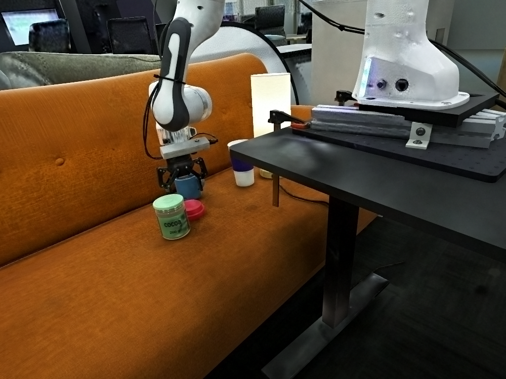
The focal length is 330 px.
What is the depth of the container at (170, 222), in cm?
91.3
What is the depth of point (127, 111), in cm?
112.1
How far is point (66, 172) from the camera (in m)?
0.99
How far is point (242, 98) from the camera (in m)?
1.48
